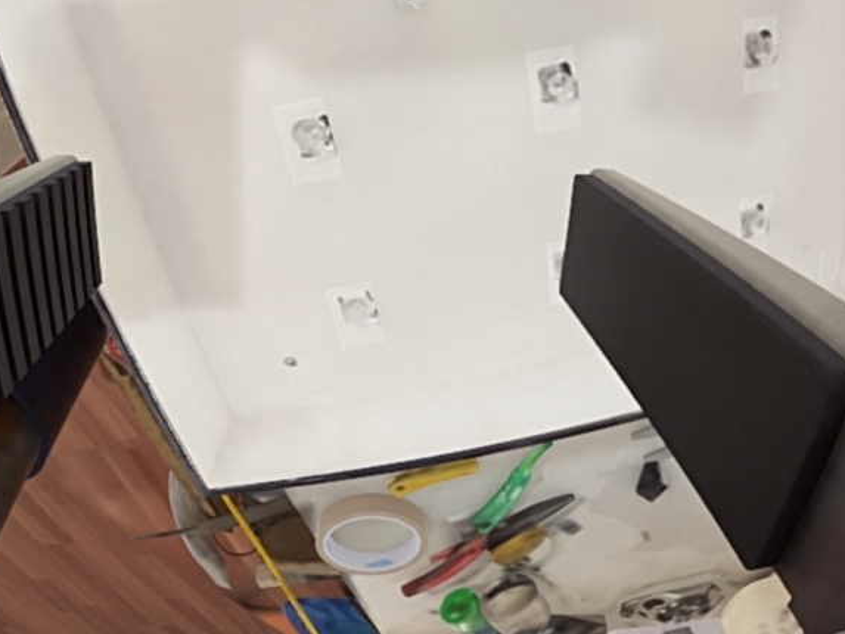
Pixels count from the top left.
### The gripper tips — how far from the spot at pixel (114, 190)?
0.249 m, roughly.

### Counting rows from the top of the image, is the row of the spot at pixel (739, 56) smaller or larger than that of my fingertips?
The row number is smaller for the spot at pixel (739, 56).

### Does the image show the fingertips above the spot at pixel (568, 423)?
Yes.

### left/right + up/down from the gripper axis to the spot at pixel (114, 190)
It's 0.119 m to the left and 0.051 m down in the gripper's frame.

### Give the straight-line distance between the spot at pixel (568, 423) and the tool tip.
Approximately 0.347 m.

